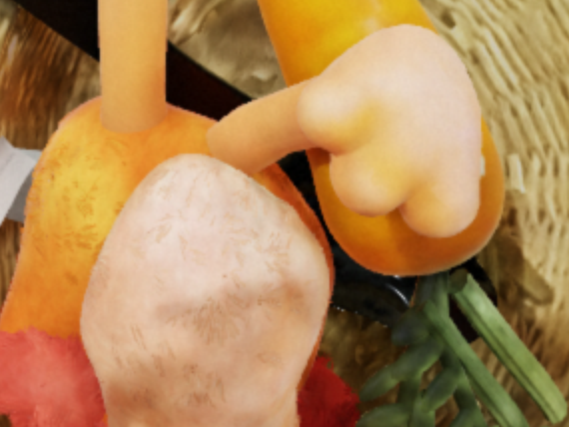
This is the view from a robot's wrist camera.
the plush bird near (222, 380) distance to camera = 16.3 centimetres
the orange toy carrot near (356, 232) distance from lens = 18.2 centimetres
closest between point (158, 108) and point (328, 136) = point (328, 136)
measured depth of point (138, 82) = 17.6 centimetres
